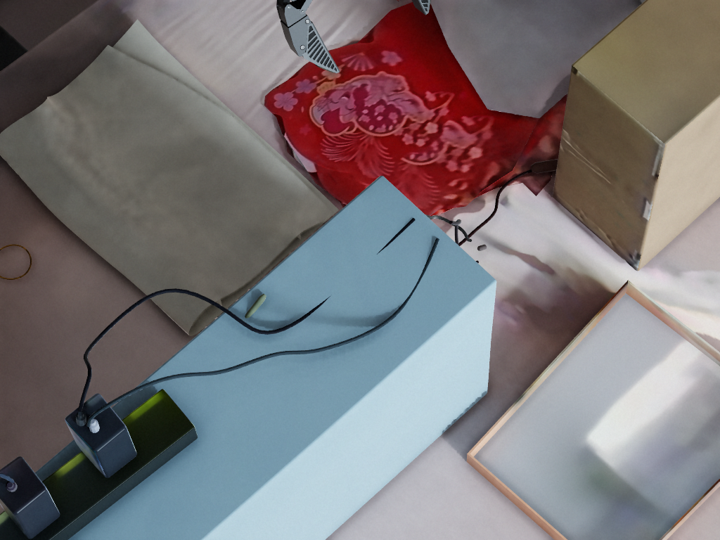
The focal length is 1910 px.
Camera-to-flat bag @ (162, 183) range? Answer in a sentence.
Answer: Along the camera's viewing axis, the flat bag @ (162, 183) is 207 centimetres out.
What's the depth to the spot at (392, 79)? Answer in a sentence.
Answer: The image puts the spot at (392, 79) at a depth of 212 centimetres.
Between the black cables @ (91, 420) and the spot at (369, 103), which is at greater depth? Answer in a sentence.
Answer: Of the two, the black cables @ (91, 420) and the spot at (369, 103), the farther is the spot at (369, 103).
does the camera sit more than 80 centimetres from the spot at (709, 20)
True or false?
Answer: True
How much distance lies between the black cables @ (91, 420) and the flat bag @ (162, 183), point to point? Answer in a sentence.
Answer: distance from the black cables @ (91, 420) to the flat bag @ (162, 183) is roughly 56 centimetres
